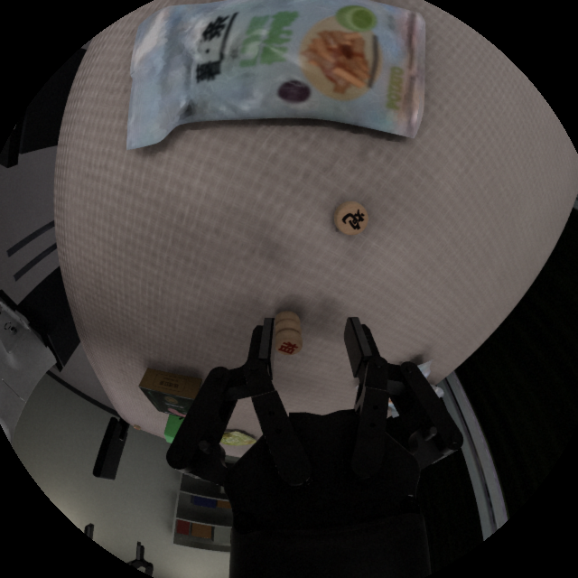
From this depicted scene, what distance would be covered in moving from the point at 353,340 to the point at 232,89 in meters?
0.168

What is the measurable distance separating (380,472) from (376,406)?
0.031 m

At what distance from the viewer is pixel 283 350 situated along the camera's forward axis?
185mm

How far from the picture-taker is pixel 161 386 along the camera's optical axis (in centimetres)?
24.5

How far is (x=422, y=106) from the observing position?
0.090 metres

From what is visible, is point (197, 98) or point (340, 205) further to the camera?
point (340, 205)

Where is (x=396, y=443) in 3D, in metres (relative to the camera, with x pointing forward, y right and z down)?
(0.071, 0.047, 0.068)

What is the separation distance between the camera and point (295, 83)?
0.082m

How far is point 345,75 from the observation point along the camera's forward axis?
0.255 feet

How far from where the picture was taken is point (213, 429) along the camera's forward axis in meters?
0.085

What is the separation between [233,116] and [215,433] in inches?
6.83

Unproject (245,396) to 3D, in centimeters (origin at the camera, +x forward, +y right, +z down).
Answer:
(11.1, -2.4, 6.0)

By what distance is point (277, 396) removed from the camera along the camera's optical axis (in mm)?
90

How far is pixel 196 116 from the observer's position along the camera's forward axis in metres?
0.098

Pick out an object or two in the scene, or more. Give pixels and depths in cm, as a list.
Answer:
- wooden disc (293, 343): 18.0 cm
- yellow green snack bag (238, 438): 39.7 cm

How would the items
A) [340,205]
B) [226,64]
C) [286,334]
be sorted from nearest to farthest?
[226,64] → [340,205] → [286,334]

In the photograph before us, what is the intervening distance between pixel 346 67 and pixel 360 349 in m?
0.165

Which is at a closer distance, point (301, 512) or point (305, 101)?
point (301, 512)
